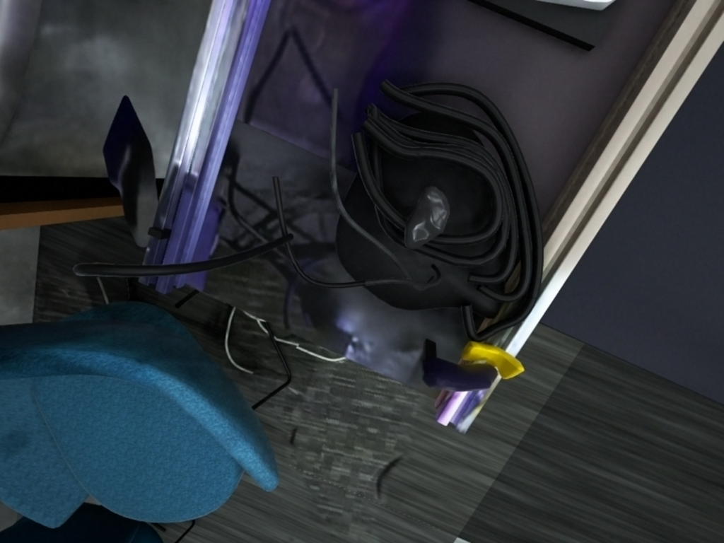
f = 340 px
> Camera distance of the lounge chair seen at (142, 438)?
827 mm
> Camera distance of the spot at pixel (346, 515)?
1381 mm
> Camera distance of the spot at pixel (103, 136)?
442 mm
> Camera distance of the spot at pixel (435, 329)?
279 mm
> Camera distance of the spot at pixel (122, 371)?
559 mm
